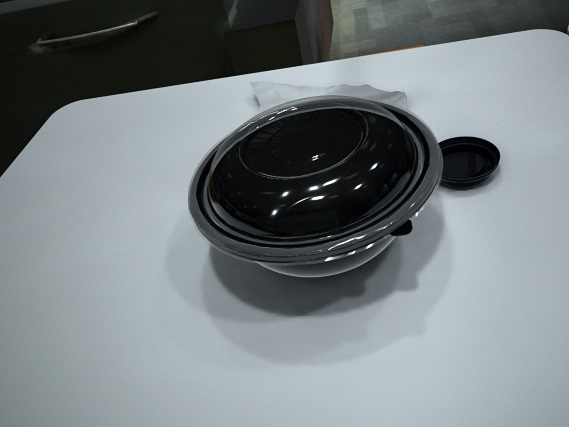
The z-distance from the camera to point (x=10, y=357) is 0.580 m.
From the lens, the black bowl seen at (x=202, y=180) is about 0.577 m away.
The 3D distance between the black bowl seen at (x=202, y=180) and the black lid seen at (x=461, y=168) comes to 0.306 m.
Relative to the camera, point (x=509, y=323) sits at a depth of 0.474 m.
From the viewpoint of this photo, the black lid seen at (x=461, y=168) is 0.640 m away.
